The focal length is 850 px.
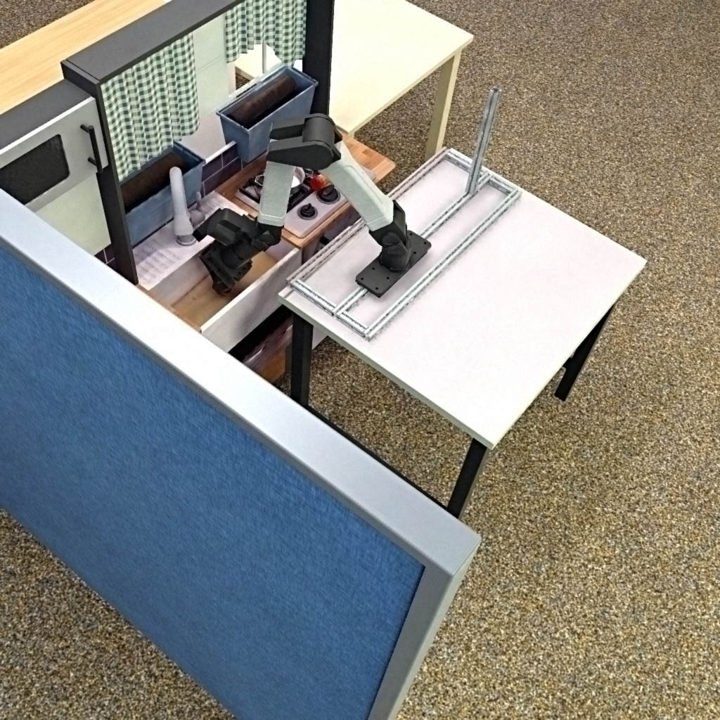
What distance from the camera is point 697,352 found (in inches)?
101.48

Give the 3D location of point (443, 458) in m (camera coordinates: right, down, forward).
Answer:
(0.224, 0.264, 2.289)

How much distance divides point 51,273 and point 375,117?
2.432 meters

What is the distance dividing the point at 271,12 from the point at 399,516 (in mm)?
1458

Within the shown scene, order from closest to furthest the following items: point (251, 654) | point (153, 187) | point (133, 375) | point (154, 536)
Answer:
point (133, 375), point (154, 536), point (251, 654), point (153, 187)

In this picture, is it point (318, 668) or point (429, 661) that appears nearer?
point (318, 668)

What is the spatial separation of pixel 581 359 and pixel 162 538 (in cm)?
138.3

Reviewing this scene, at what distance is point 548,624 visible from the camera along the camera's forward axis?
204.5cm

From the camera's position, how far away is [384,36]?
2552 millimetres

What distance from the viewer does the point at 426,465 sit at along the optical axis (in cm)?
227.2

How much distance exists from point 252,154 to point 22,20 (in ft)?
5.870

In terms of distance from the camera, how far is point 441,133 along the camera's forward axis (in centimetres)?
287.1

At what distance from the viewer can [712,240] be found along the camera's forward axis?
9.415 feet

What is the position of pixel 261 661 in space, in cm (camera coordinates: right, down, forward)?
(-15.4, 47.3, 133.1)

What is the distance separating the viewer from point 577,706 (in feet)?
6.361

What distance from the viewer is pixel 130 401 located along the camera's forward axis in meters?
0.932

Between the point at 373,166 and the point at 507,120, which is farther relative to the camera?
the point at 507,120
